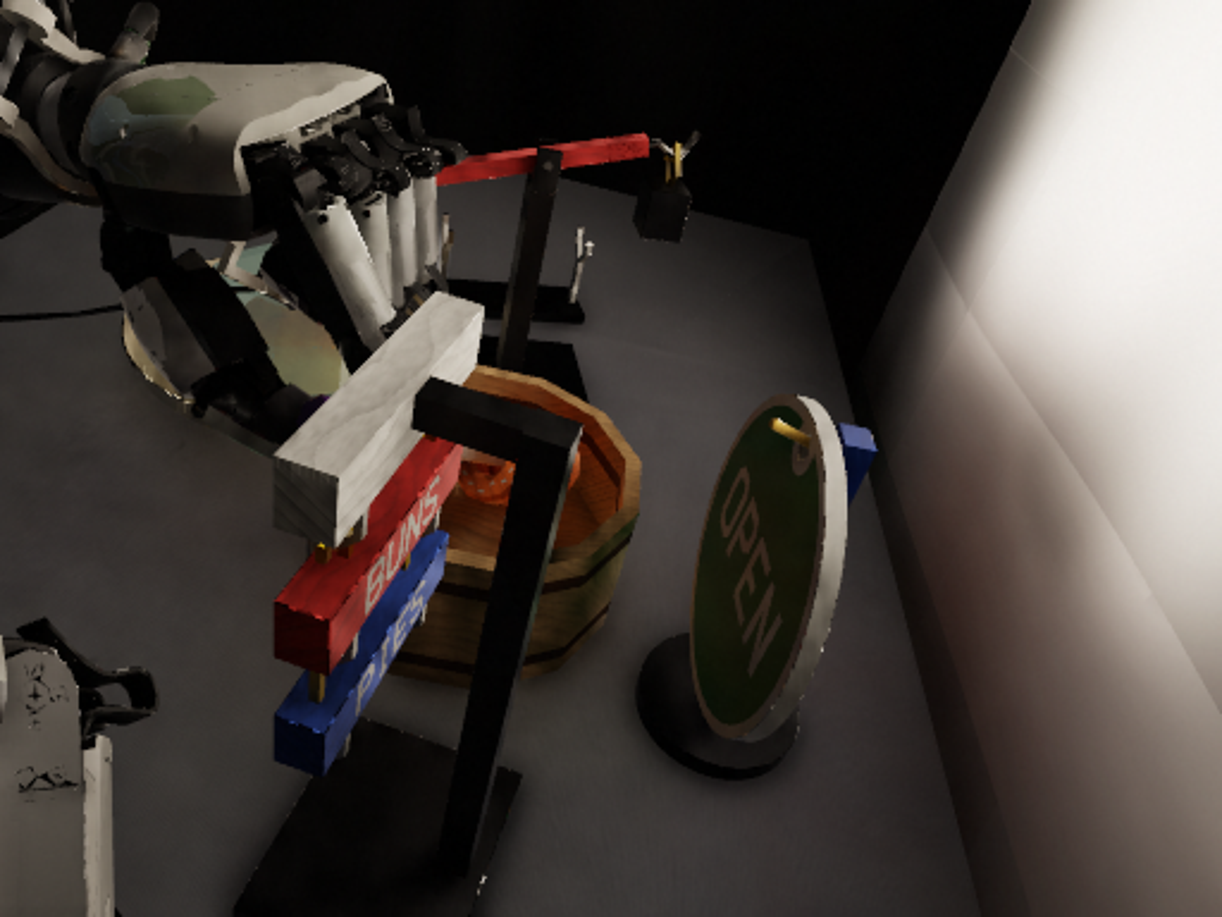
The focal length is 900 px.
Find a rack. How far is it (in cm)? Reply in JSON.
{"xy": [547, 309], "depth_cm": 66.9}
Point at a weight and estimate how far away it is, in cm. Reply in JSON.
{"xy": [652, 208], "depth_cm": 51.8}
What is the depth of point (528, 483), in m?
0.214
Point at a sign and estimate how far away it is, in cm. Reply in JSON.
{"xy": [769, 600], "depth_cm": 32.9}
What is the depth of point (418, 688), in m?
0.389
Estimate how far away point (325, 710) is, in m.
0.233
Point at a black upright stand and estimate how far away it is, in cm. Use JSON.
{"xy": [545, 151], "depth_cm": 48.7}
